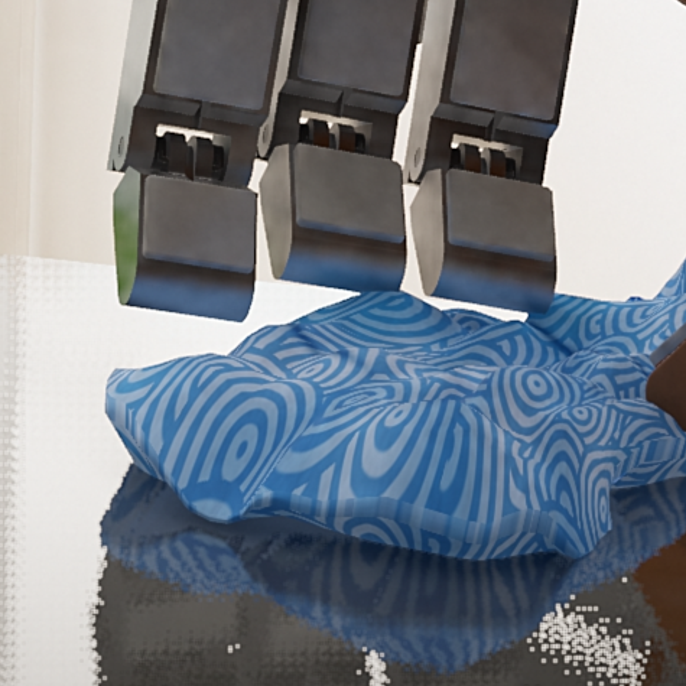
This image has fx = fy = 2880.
sensor-to-surface at <239, 103> distance (cm): 66.6
the blue cloth at <537, 426> depth estimate (cm): 59.3
nearest to cam (the surface at <373, 558>|the surface at <351, 327>): surface at <373, 558>
estimated depth of the surface at <357, 308> (cm): 66.5
line length the surface at <351, 327> to the surface at <239, 103> (cm): 5.9
the surface at <373, 558> to the surface at <234, 558> dist (cm): 2.8
greater camera distance (the surface at <537, 321>, the surface at <178, 481>): surface at <537, 321>
